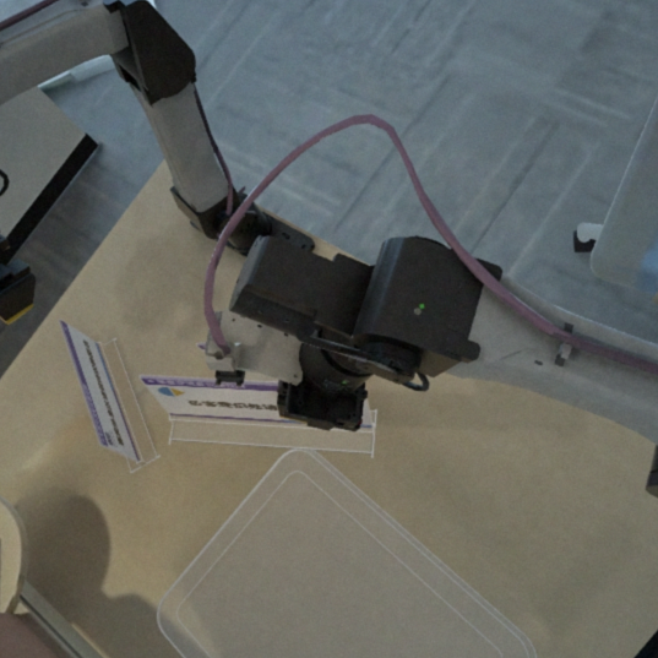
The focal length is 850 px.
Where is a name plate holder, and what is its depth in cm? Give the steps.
Position in the image: (123, 406)
Opposite edges: (86, 335), (137, 469)
Size in pixels = sqrt((137 - 86)^2 + (469 - 335)^2) = 143 px
True size: about 20.6 cm
Depth = focal length * true size / size in pixels = 850 * 20.6 / 143 = 122.4 cm
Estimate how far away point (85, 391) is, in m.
1.11
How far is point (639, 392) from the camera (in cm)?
52.2
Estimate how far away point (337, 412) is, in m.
0.67
